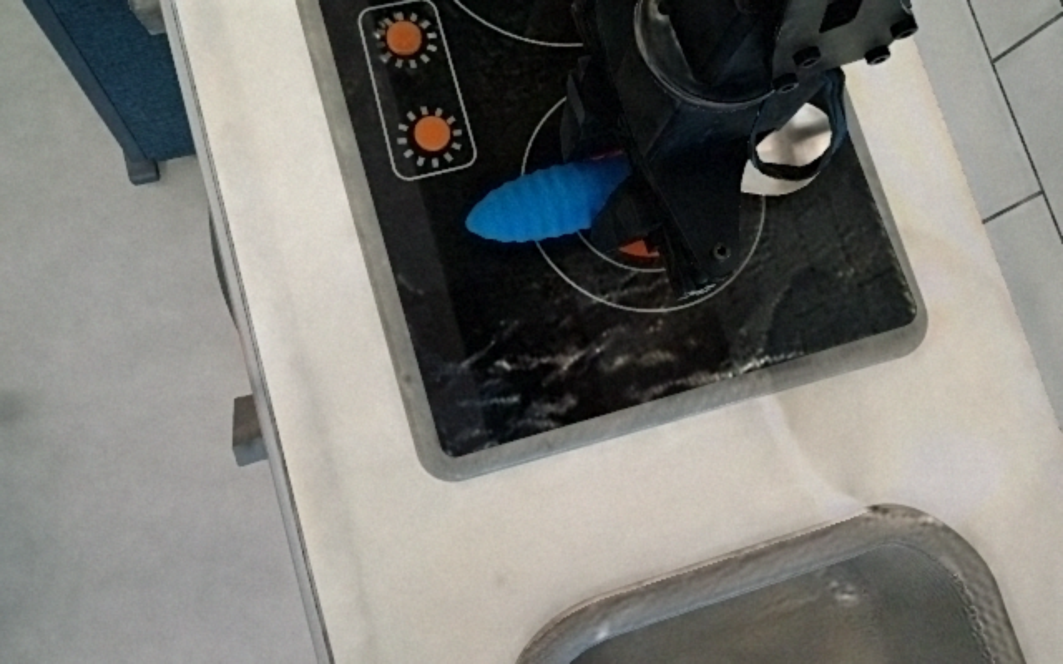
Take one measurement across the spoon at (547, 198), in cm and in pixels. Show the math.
Real span ~ 2.3 cm
Edges: (541, 169), (556, 237)
Span in pixels = sqrt((556 - 541)**2 + (237 - 169)**2) = 70 px
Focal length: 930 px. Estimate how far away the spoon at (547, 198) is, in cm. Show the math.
Depth = focal length * real span / span in pixels = 930 * 2.3 / 70 = 30.6 cm
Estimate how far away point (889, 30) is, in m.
0.203
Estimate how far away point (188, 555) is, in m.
0.935
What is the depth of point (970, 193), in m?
0.364
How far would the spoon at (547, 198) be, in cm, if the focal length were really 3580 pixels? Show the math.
Depth = focal length * real span / span in pixels = 3580 * 2.3 / 70 = 117.6 cm
